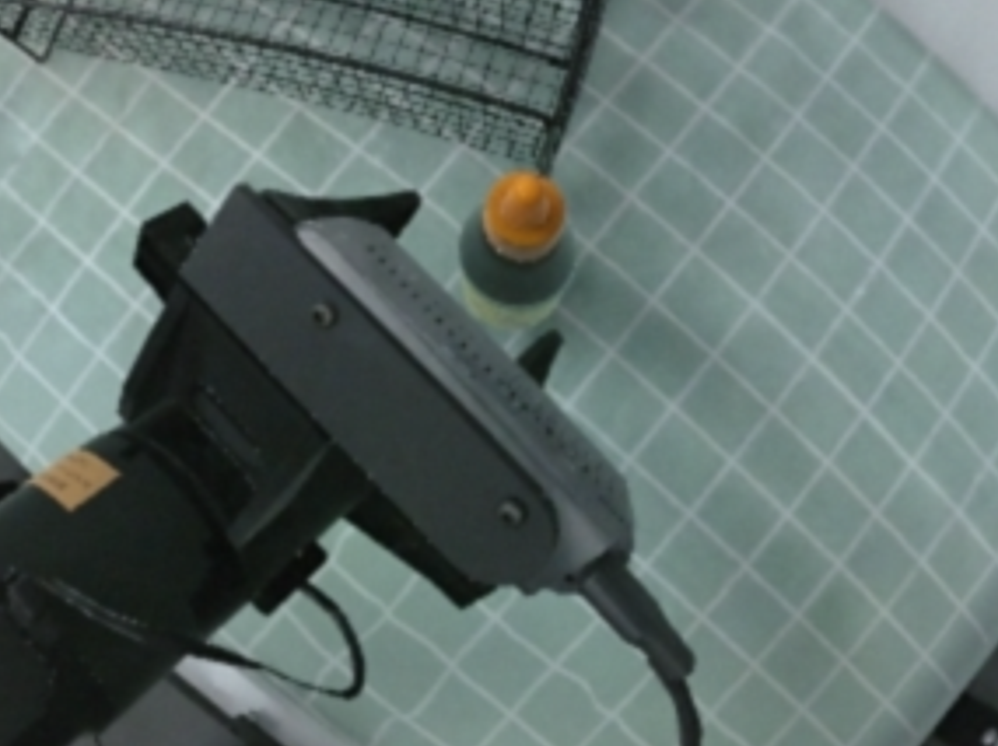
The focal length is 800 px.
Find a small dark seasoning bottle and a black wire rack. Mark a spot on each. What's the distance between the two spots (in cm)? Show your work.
Small dark seasoning bottle: at (513, 281), depth ≈ 33.1 cm
Black wire rack: at (551, 127), depth ≈ 32.3 cm
Gap across the image ≈ 7.2 cm
Depth gap = 33.1 - 32.3 = 0.8 cm
Distance = √(gap across the image² + depth gap²) = √(7.2² + 0.8²) = 7.2 cm
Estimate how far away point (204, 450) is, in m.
0.173
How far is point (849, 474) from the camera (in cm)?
41.7
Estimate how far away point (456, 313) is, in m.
0.146
